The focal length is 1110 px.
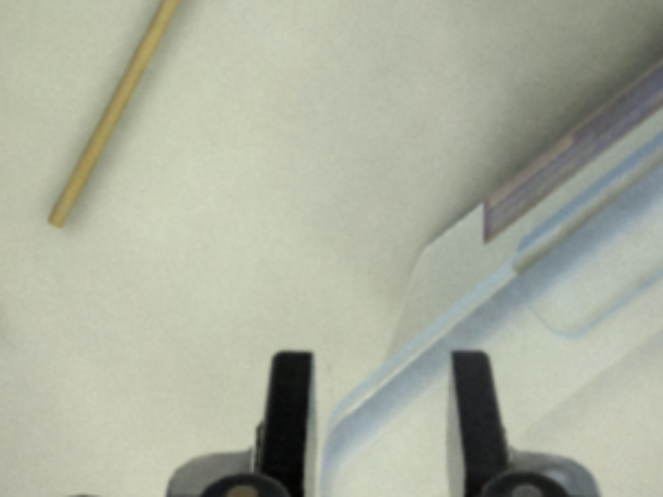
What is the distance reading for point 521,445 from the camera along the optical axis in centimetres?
24.4

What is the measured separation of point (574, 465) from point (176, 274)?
0.768ft

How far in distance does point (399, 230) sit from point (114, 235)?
0.093 meters

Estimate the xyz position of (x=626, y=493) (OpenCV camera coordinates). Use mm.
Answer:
(66, 55, 247)

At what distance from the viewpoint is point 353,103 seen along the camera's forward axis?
1.133 feet

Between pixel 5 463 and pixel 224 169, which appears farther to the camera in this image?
pixel 5 463

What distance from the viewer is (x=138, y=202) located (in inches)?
14.26

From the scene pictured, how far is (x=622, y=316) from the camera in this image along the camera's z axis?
8.93 inches

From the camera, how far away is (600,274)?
225 millimetres

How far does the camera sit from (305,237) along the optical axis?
36.4 centimetres

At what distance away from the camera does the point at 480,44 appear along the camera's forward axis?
33.6 cm

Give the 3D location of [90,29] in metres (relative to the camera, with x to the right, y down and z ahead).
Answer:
(-0.073, -0.067, 0.340)

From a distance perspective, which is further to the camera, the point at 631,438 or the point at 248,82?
the point at 248,82

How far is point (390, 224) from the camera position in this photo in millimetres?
361

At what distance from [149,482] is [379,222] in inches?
5.21

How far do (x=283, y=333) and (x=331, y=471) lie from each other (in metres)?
0.133

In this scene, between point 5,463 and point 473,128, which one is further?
point 5,463

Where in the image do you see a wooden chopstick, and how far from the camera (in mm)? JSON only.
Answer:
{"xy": [68, 204], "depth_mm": 358}
